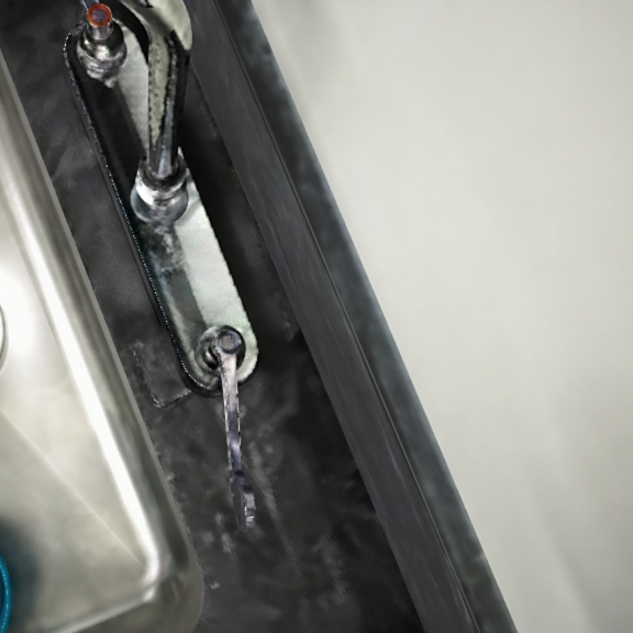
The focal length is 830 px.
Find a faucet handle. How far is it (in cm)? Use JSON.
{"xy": [246, 521], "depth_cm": 40.6}
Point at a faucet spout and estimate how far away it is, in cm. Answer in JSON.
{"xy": [167, 23], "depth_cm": 28.5}
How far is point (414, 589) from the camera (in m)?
0.499
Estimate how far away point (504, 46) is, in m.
0.247
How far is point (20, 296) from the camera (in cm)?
66.3
